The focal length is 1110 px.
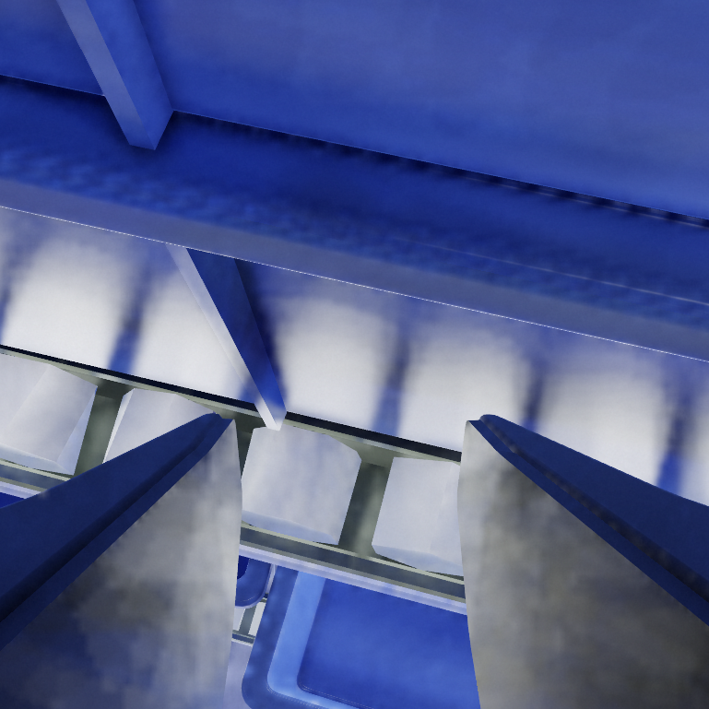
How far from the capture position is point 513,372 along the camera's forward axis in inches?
8.03

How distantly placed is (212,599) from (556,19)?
58 mm

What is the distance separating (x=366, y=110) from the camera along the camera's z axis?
0.399 feet

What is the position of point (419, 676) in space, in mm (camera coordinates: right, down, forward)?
(46, 228, 798)

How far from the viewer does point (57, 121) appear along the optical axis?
134mm

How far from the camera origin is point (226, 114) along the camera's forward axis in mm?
131

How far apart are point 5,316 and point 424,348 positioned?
0.110m

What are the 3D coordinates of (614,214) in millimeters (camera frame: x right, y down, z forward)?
(30, -16, 130)

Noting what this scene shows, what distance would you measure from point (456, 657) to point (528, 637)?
763 mm

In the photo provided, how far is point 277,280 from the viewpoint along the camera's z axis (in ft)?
0.611

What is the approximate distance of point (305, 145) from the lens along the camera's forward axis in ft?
0.436

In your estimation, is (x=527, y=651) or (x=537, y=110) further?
(x=537, y=110)

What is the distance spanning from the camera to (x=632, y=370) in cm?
18.6

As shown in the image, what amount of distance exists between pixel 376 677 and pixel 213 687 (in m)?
0.744

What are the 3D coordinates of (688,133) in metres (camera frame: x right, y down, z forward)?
(0.033, -0.022, 0.111)

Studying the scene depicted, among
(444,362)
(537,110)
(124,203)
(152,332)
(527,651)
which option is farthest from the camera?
(152,332)

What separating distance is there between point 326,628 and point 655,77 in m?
0.741

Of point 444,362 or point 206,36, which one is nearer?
point 206,36

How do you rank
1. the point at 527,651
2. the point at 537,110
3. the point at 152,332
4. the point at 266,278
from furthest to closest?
the point at 152,332 → the point at 266,278 → the point at 537,110 → the point at 527,651

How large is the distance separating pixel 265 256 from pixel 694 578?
0.102 m

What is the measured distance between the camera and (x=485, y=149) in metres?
0.124

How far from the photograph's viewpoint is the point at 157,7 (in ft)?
0.366

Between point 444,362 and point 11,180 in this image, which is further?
point 444,362
